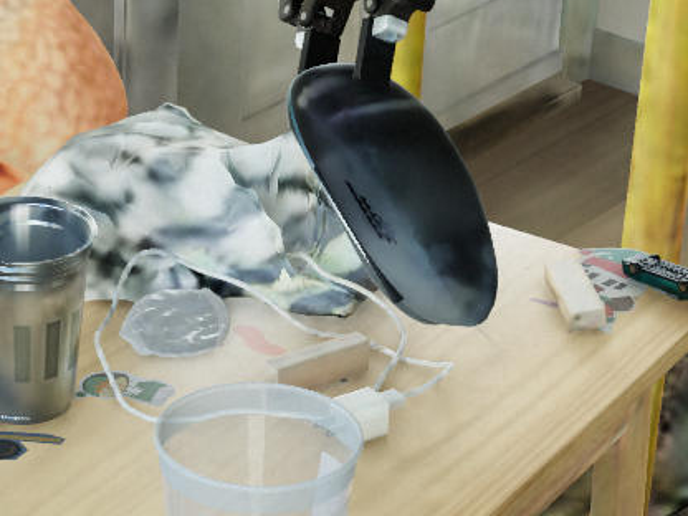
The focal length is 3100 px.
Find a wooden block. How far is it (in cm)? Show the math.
Location: (298, 372)
Edges: (312, 345), (325, 384)
Size in pixels = √((325 − 312)² + (384 − 345)²) = 41 px
Actual size ≈ 2.7 cm
Depth = focal length × actual size ÷ size in pixels = 3100 × 2.7 ÷ 41 = 204.1 cm
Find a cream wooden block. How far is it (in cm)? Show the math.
Location: (579, 318)
Edges: (557, 303), (593, 284)
Size in pixels = √((593 − 557)² + (303 − 284)²) = 41 px
Actual size ≈ 2.8 cm
Depth = focal length × actual size ÷ size in pixels = 3100 × 2.8 ÷ 41 = 211.7 cm
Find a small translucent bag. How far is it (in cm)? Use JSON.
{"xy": [161, 333], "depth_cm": 203.9}
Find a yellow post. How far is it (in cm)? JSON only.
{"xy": [667, 184], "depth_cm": 302.8}
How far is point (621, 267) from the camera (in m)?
2.179
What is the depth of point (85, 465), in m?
1.903
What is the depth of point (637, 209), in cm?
304.9
